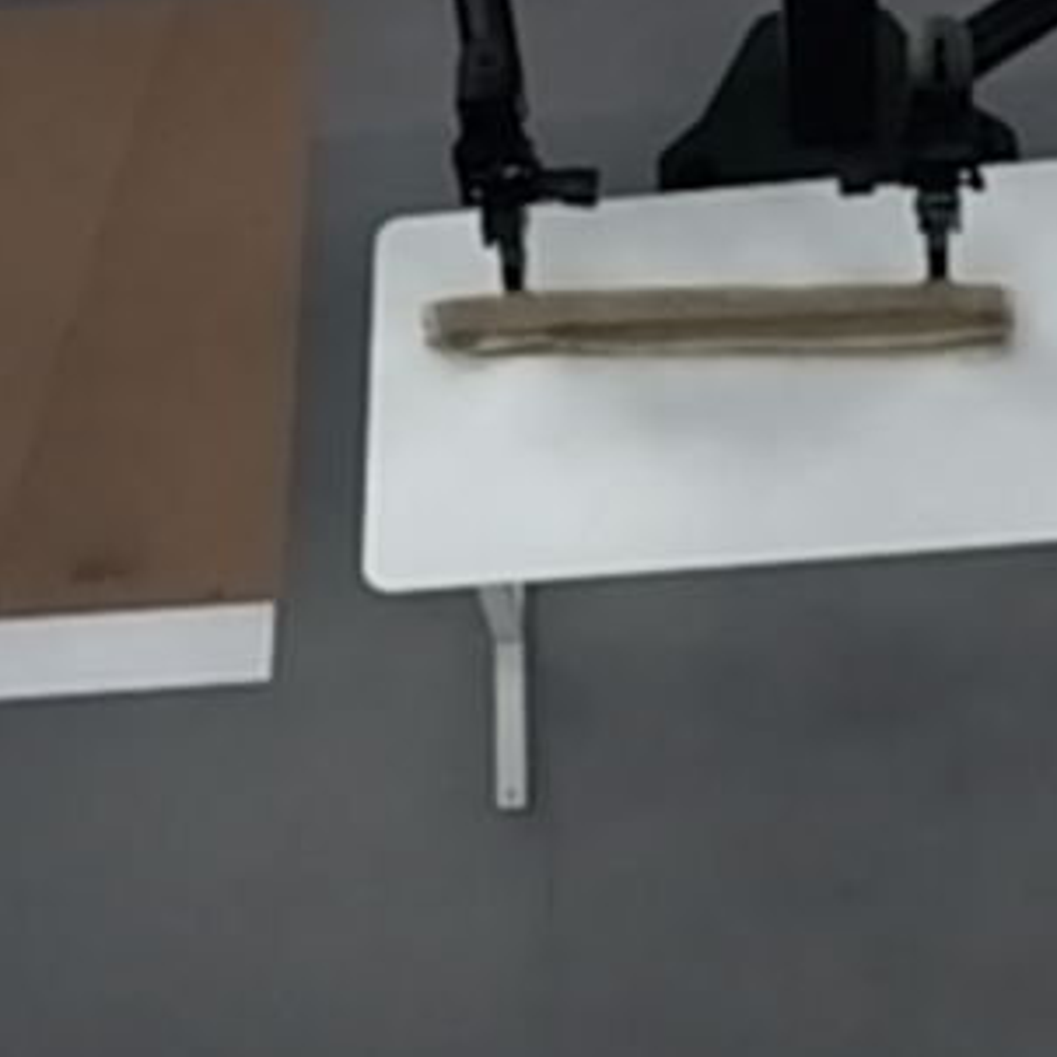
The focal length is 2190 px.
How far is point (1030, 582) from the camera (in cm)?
357.8
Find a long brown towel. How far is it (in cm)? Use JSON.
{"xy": [827, 334], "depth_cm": 292.6}
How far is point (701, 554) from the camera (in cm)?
277.3
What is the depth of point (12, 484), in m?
3.860
